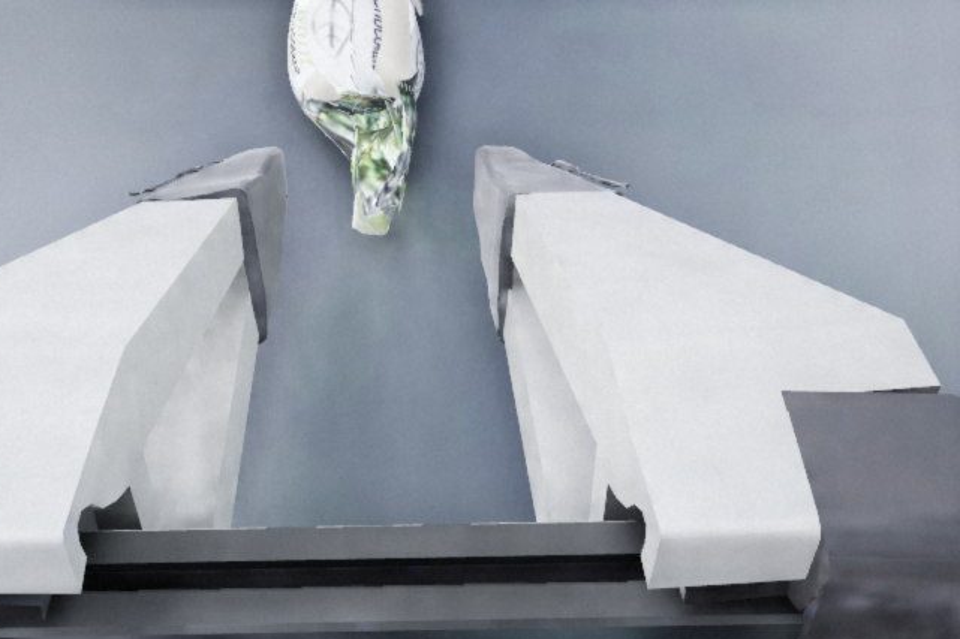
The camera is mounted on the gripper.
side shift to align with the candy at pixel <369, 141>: Left: 0.2 cm.
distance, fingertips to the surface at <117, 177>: 5.3 cm.
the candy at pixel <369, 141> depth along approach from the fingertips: 2.1 cm.
